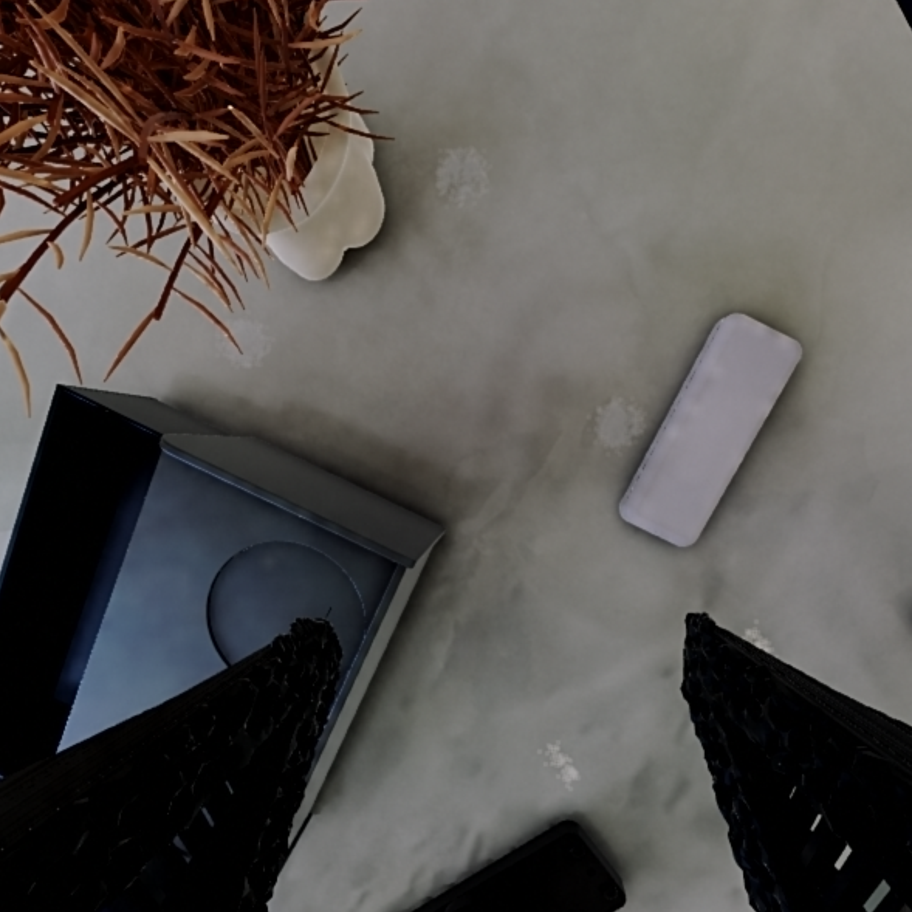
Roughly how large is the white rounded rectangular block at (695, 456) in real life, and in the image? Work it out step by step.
Real size ≈ 13.2 cm
Edges: (654, 534), (766, 325)
Size in the image = √((766 - 654)² + (534 - 325)²) = 237 px
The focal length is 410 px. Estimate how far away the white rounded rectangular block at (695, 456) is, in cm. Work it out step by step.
Depth = focal length × real size / size in the image = 410 × 13.2 / 237 = 22.8 cm
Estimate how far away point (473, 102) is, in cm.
24.0
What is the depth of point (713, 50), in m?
0.231
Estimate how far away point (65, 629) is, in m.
0.281
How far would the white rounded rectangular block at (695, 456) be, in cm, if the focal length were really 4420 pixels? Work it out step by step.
Depth = focal length × real size / size in the image = 4420 × 13.2 / 237 = 246.2 cm
